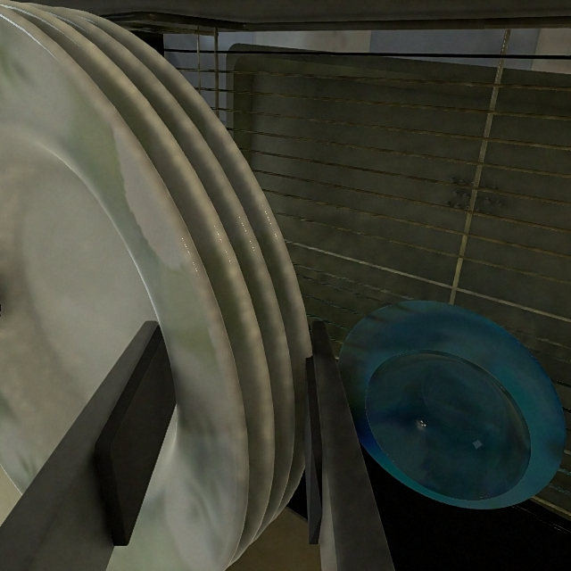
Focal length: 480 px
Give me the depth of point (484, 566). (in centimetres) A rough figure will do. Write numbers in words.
Seventy-one centimetres.
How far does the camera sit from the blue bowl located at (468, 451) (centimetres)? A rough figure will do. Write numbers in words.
Forty-five centimetres.
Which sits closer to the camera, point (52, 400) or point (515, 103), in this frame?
Point (52, 400).
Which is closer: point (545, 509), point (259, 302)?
Point (259, 302).
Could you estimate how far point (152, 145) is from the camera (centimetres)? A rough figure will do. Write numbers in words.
Eleven centimetres.
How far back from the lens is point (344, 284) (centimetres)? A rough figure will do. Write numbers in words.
Fifty-nine centimetres.
